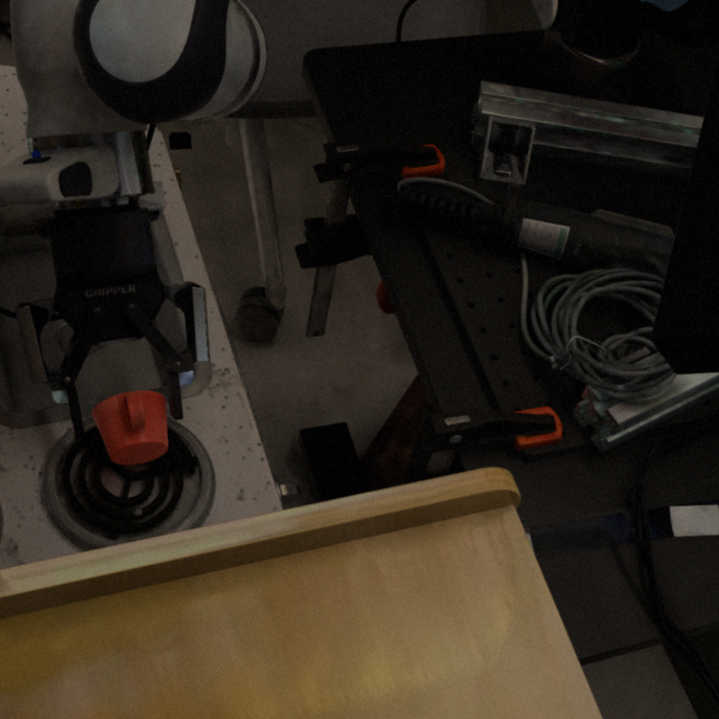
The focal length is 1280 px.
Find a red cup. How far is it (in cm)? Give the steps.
Location: (144, 426)
Edges: (101, 435), (166, 419)
Span in pixels = √((166 - 101)² + (435 - 419)²) = 67 px
Real span ≈ 5.1 cm
Depth = focal length × real span / span in pixels = 1280 × 5.1 / 67 = 97.4 cm
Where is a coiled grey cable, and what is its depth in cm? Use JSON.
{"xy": [633, 374], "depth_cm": 89.8}
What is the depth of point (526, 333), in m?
0.98
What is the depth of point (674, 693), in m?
1.65
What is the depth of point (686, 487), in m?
0.96
